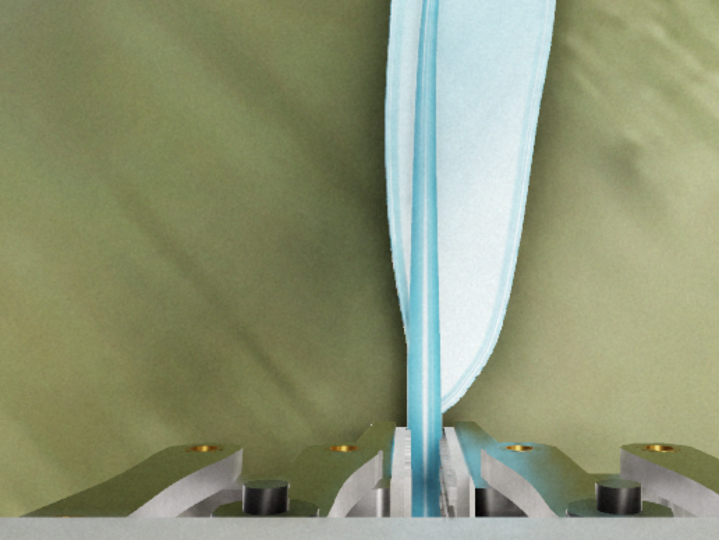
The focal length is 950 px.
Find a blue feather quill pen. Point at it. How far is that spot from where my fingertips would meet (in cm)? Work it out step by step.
Where the fingertips would meet: at (424, 482), depth ~ 19.4 cm
Blue feather quill pen: at (445, 246), depth ~ 20.0 cm
Ahead = object depth - fingertip depth = 20.0 - 19.4 = 0.6 cm
Right of the fingertips ~ 0.4 cm
Down from the fingertips ~ -4.8 cm
Distance = sqrt(ahead**2 + right**2 + down**2) = sqrt(0.6**2 + 0.4**2 + (-4.8)**2) = 4.9 cm
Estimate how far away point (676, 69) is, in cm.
22.8
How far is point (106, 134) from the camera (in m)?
0.226
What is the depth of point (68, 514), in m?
0.097
